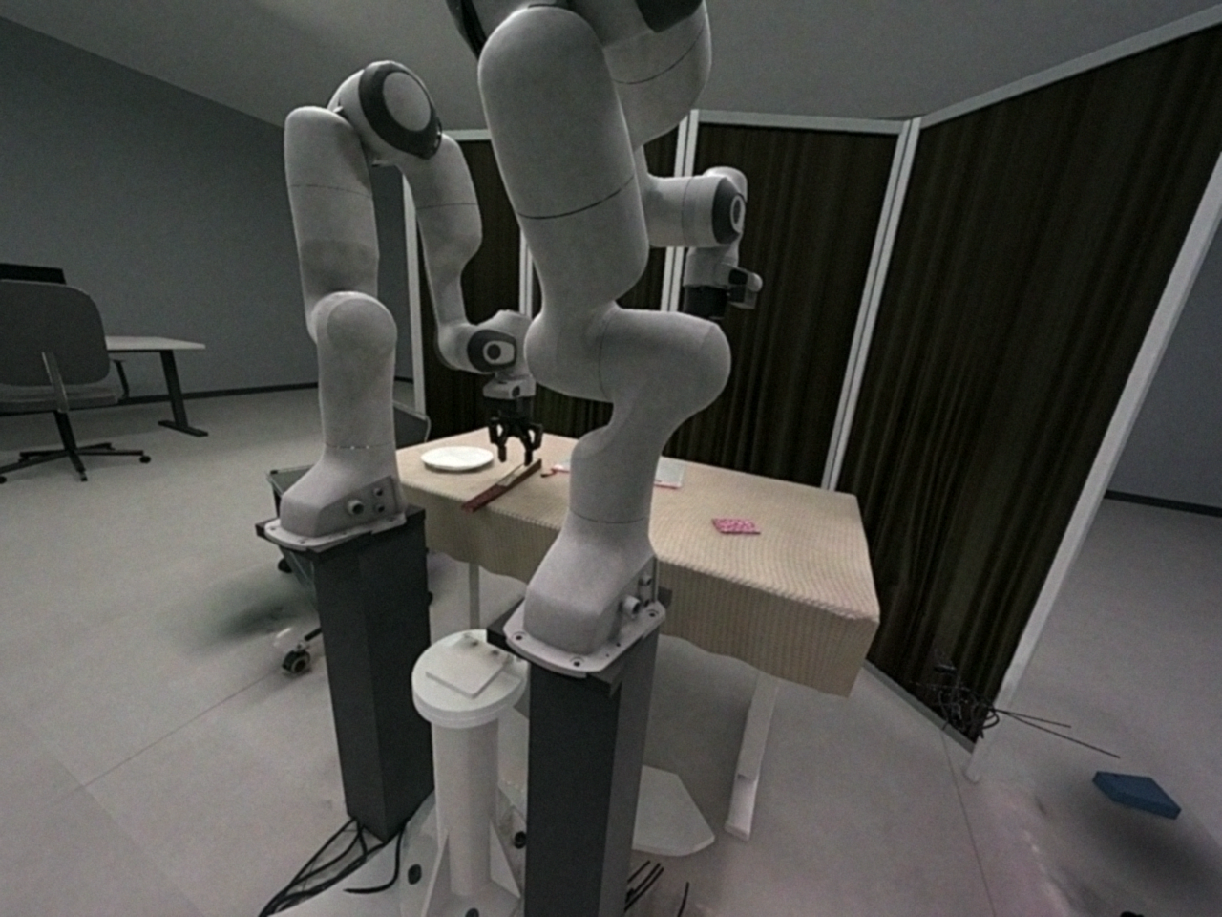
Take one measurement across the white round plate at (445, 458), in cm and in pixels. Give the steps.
Physical span ≈ 17.4 cm
Edges: (421, 458), (491, 458)
Apparent span = 491 - 421 = 70 px
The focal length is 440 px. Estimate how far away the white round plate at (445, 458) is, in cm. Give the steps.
Depth = focal length × physical span / apparent span = 440 × 17.4 / 70 = 109.4 cm
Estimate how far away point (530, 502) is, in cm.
96.1
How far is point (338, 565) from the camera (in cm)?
79.0
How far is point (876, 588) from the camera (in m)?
1.454
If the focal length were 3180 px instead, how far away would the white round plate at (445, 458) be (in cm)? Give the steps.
Depth = focal length × physical span / apparent span = 3180 × 17.4 / 70 = 790.5 cm
